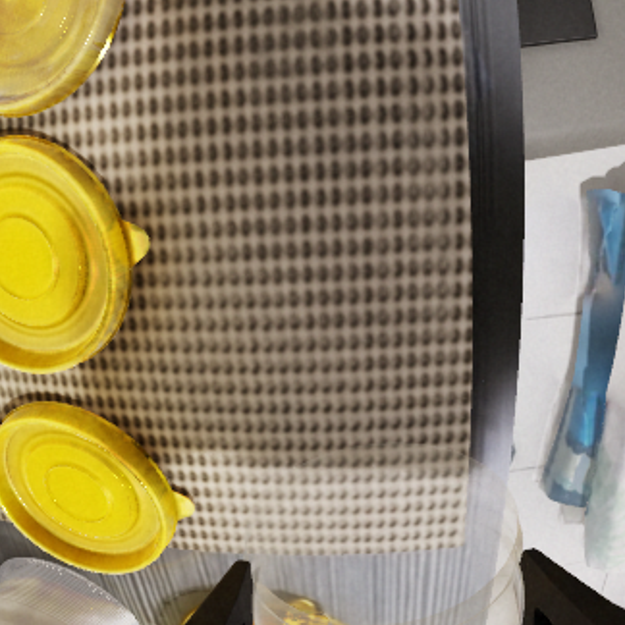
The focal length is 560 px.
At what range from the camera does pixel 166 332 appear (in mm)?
153

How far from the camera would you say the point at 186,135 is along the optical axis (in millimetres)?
133

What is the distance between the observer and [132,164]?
137mm

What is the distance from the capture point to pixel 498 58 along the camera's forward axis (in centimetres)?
12.1

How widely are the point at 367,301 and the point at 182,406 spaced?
2.47 inches

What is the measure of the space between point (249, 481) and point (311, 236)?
0.080 m

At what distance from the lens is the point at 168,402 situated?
0.161 meters

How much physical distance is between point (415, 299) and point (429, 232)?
1.8 cm

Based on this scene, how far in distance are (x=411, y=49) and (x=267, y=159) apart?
0.146ft

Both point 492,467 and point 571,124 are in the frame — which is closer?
point 492,467

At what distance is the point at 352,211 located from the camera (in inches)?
5.37

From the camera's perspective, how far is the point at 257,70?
0.412 ft

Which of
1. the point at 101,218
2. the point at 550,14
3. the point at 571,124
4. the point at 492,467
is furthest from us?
the point at 571,124

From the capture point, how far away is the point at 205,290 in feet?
0.483

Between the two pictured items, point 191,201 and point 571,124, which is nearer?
point 191,201

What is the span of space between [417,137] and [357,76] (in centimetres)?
2.1

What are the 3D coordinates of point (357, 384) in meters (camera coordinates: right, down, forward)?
(0.012, 0.020, 0.154)

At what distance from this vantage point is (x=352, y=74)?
0.408 ft

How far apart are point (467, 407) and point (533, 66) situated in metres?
0.548

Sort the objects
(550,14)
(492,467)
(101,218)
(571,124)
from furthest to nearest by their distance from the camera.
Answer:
(571,124) → (550,14) → (492,467) → (101,218)

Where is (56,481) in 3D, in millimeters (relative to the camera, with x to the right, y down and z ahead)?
(-85, 61, 172)

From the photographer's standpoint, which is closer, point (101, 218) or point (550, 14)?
point (101, 218)

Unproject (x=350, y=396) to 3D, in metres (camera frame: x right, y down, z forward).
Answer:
(0.010, 0.024, 0.155)
